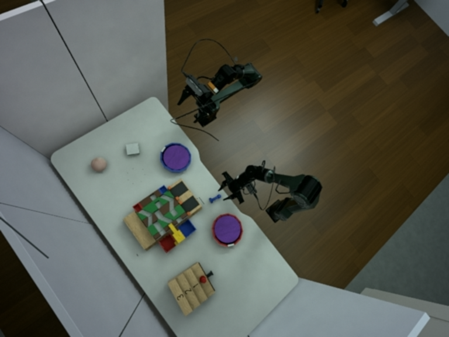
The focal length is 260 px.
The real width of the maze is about thirty-two centimetres.
